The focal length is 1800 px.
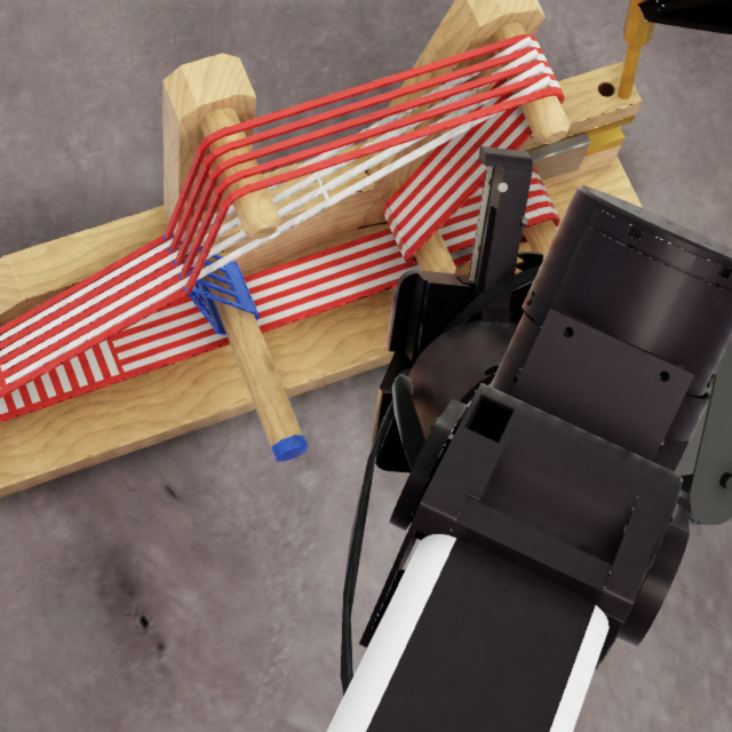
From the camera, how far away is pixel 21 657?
2.517 ft

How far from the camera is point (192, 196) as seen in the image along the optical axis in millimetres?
677

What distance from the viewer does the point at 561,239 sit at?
53.9 centimetres

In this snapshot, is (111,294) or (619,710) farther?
(619,710)

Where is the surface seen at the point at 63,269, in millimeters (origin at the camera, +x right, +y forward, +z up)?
(-125, 747, 40)

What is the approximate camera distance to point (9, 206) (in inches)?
33.20

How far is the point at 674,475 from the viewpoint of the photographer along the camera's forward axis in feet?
1.589

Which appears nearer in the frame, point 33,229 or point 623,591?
point 623,591

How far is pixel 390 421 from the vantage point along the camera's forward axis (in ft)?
2.121

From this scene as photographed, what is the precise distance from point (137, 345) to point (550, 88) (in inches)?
8.56

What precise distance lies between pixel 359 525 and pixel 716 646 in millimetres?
229

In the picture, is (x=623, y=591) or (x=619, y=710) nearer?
(x=623, y=591)

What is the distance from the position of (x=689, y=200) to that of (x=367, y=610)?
260mm

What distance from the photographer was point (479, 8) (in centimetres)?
67.8

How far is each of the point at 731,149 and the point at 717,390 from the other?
0.316m

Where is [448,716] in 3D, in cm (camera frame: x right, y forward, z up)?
(1.9, 40.9, -7.9)

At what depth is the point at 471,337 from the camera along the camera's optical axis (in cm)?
61.5

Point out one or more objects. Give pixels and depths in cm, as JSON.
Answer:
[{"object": "heddle peg", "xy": [288, 448], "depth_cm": 74.1}, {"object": "pin", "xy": [641, 30], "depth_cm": 74.8}, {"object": "warp", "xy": [57, 363], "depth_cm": 72.4}]
